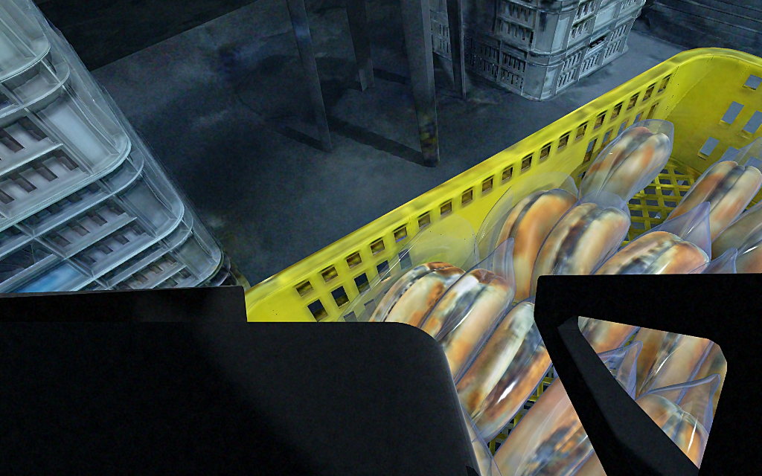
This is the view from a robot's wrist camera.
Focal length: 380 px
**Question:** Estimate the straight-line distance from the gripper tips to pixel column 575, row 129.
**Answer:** About 37.0 cm

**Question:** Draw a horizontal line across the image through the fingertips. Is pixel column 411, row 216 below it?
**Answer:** No

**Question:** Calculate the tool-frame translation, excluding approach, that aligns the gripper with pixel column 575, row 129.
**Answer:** Right 20.1 cm, then up 5.4 cm

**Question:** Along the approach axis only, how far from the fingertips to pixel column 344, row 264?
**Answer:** About 21.6 cm

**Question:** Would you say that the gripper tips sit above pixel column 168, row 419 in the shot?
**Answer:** Yes

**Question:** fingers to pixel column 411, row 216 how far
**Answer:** About 23.6 cm

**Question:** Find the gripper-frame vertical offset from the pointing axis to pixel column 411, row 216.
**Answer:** Down 2.4 cm

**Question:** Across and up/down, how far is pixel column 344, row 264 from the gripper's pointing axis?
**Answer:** Left 3.6 cm, then down 6.4 cm

